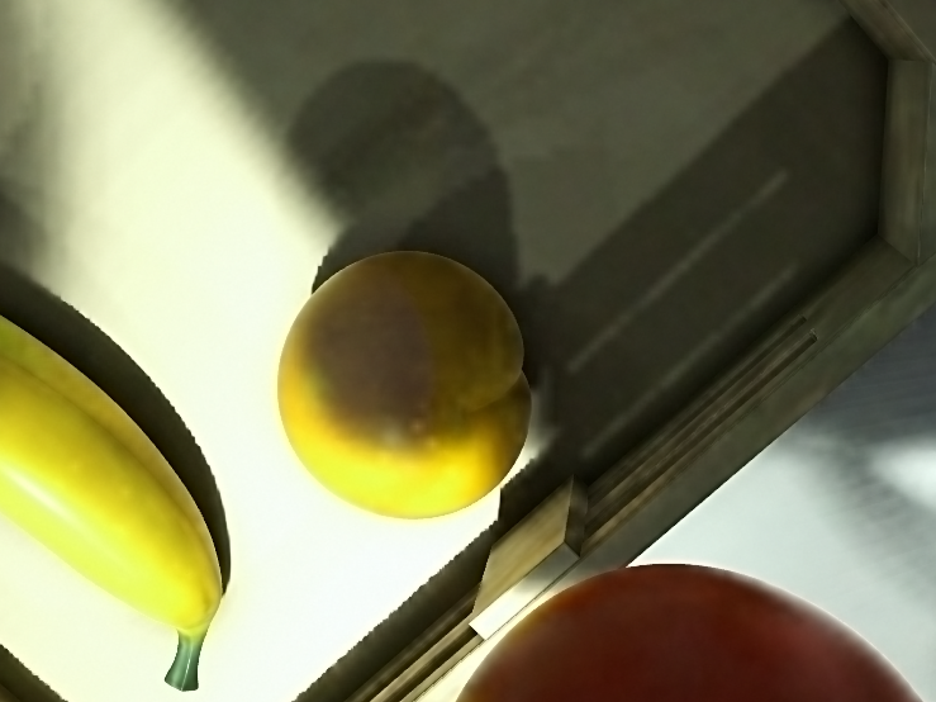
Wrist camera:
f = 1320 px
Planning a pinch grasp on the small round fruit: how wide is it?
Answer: 5.5 cm.
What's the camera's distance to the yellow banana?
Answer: 31.3 cm.
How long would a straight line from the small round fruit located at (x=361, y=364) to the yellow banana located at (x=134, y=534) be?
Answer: 7.9 cm.
